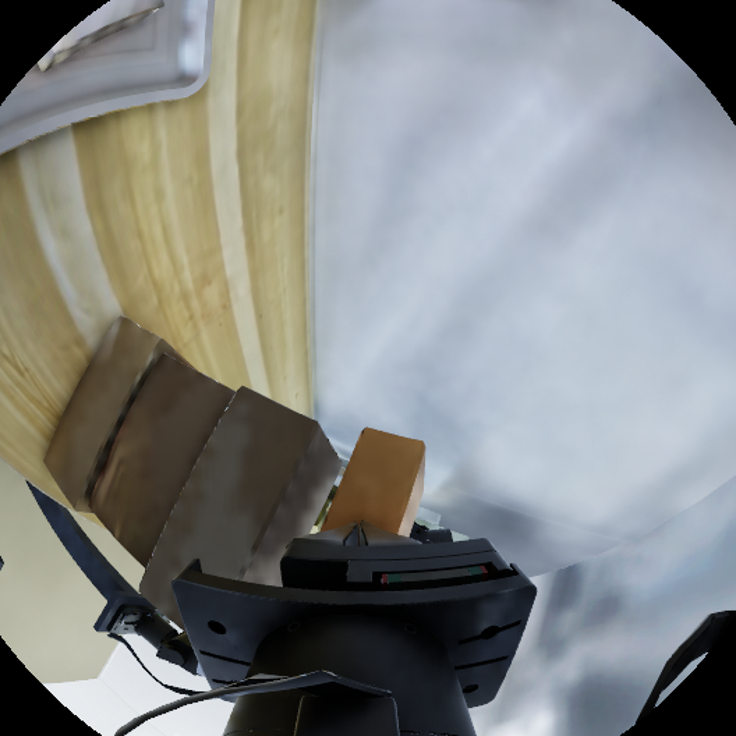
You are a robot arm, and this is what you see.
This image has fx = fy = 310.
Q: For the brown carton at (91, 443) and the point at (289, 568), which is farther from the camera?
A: brown carton at (91, 443)
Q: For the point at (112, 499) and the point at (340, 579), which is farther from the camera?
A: point at (112, 499)
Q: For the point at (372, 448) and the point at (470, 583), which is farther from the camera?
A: point at (372, 448)
